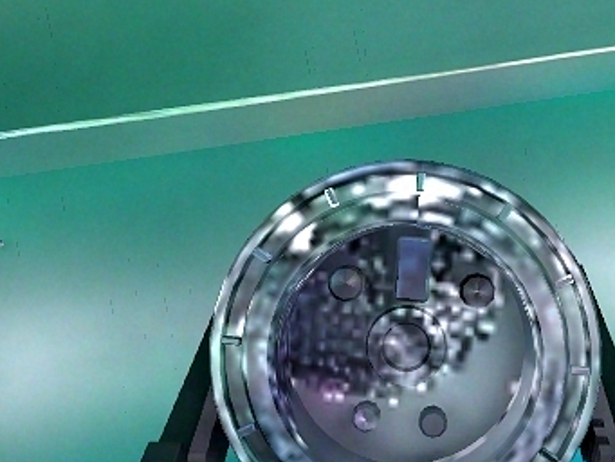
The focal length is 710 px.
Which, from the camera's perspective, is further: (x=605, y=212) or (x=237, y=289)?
(x=605, y=212)

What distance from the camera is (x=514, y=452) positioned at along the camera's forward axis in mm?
113

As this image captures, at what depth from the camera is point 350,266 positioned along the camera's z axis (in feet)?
0.420

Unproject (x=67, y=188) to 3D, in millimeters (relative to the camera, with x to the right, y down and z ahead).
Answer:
(-111, -20, 356)

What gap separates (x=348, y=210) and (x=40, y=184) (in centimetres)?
27.4

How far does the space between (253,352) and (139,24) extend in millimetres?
279

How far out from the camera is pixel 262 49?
0.352 m

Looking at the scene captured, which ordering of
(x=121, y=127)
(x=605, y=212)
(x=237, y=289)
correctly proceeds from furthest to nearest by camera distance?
(x=121, y=127) → (x=605, y=212) → (x=237, y=289)

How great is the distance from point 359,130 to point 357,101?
1.4 cm

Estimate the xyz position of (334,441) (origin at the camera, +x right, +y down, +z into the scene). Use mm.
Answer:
(5, 38, 131)

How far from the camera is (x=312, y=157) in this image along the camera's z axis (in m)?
0.339

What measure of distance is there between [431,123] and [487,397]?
22.1 centimetres

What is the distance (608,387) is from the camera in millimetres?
128

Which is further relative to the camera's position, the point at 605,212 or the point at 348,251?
the point at 605,212

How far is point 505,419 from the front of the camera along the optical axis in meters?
0.123

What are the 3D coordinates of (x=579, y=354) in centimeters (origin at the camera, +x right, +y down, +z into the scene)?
(4.6, 2.1, 11.4)

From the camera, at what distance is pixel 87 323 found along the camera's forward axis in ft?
1.158

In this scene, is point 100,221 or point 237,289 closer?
point 237,289

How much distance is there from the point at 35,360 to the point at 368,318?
267 millimetres

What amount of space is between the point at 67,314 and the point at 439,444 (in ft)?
0.863

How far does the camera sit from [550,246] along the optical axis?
0.115 metres

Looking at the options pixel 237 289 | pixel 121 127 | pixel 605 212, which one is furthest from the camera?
pixel 121 127

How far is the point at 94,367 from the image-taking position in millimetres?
352
